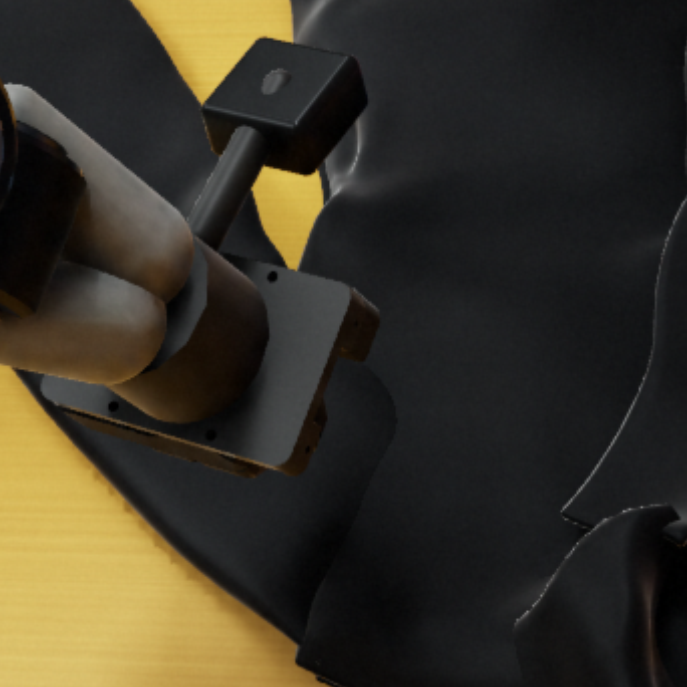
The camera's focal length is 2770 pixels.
Estimate the distance that separates point (613,483) and point (515,270). I need it in m. Reply in plain English.

Looks like 0.137 m.

Pick the nearer of point (515,270) and point (157,372). Reply in plain English.

Pretty sure it's point (157,372).

How much distance separates the camera from point (623,47)? I need it in m. Reply in plain English.

The camera is 1.229 m from point (623,47).

please estimate depth for point (432,543)
I need it in m. Reply in plain English.

Estimated at 1.014 m.

From point (623,47), how far is point (380,655)? I need it in m. Reply in plain English.

roughly 0.367 m

